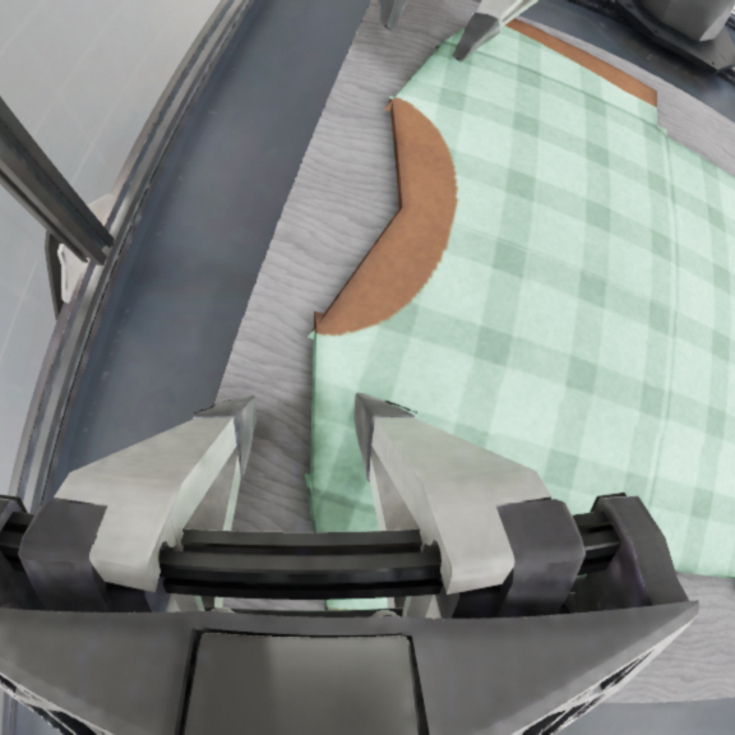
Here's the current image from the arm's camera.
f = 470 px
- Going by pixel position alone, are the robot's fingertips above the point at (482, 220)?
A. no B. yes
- A
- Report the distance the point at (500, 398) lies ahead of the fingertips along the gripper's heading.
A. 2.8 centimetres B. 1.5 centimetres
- B
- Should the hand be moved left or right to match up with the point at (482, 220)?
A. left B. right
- B
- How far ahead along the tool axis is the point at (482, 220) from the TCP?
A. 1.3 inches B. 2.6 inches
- B
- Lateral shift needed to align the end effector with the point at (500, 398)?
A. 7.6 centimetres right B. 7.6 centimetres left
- A
